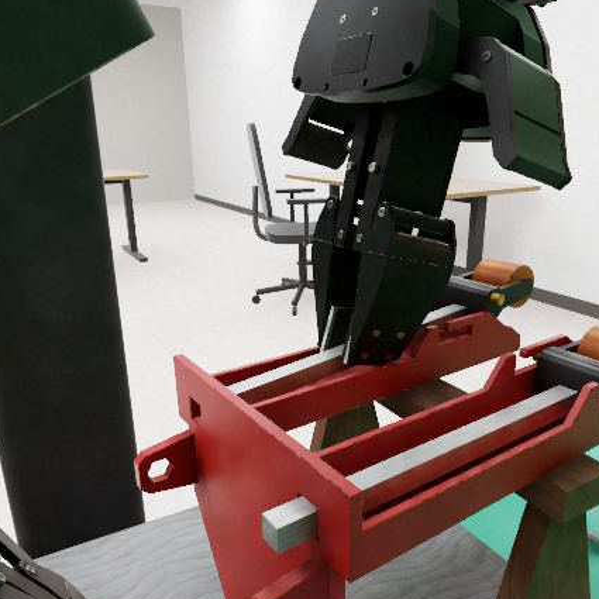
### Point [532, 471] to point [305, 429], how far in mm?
2044

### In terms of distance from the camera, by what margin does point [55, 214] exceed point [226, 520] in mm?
441

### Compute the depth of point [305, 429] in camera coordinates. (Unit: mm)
2171

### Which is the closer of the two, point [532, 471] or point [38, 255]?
point [532, 471]

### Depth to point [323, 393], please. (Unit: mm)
217

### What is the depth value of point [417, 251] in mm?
220

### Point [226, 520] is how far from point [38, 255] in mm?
529

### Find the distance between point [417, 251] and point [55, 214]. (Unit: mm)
532

